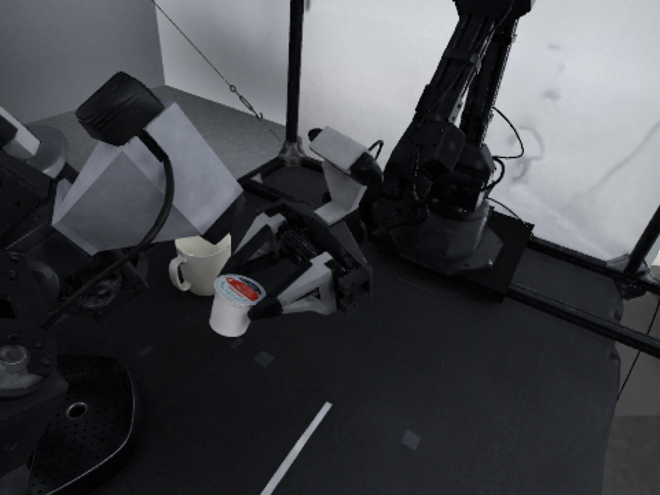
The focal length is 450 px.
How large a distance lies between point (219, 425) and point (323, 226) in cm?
27.5

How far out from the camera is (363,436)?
1.787ft

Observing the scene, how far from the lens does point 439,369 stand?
0.635m

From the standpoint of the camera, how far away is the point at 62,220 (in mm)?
213

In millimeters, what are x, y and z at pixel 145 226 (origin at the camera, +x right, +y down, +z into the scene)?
(-87, -10, 220)

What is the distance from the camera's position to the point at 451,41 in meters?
0.534

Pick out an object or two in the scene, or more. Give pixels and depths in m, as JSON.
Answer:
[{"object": "white coffee capsule", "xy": [238, 304], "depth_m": 0.423}]

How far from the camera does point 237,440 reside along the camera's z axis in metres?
0.529

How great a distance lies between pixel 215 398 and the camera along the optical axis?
57.1 cm

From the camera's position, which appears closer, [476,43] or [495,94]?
[476,43]

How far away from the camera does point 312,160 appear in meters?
1.078

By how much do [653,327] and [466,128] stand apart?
93.7 cm

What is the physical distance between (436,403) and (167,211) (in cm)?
49.8

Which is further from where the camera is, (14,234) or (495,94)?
(495,94)

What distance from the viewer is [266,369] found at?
61.2 centimetres

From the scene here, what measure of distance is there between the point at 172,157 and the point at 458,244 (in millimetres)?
625

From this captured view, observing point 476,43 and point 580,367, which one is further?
point 580,367

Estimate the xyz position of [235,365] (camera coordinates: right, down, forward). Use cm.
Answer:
(-12.5, 15.7, 61.4)
